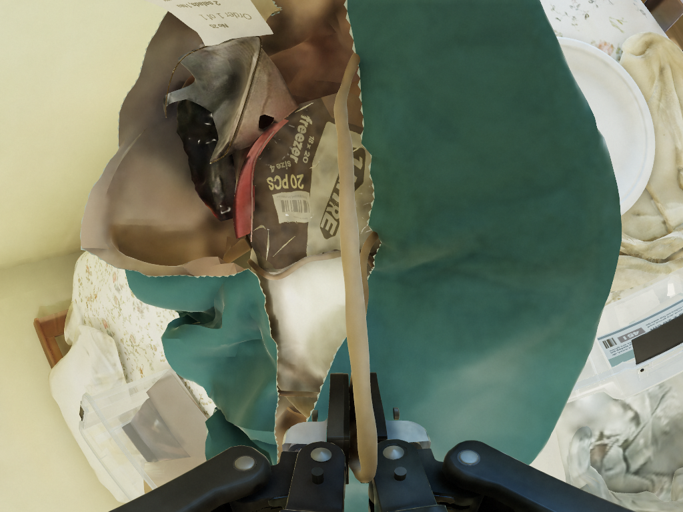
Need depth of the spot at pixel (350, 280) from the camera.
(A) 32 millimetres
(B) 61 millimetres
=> B
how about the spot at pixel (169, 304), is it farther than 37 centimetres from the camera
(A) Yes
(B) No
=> B
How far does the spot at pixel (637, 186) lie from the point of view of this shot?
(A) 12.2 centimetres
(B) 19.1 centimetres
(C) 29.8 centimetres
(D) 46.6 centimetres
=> C
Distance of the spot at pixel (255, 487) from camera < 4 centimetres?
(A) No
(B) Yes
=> A
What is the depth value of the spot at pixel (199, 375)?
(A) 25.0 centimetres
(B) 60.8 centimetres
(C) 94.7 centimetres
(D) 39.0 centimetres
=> A
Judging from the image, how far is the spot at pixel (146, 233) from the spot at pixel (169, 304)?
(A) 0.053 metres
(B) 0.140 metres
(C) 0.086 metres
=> A
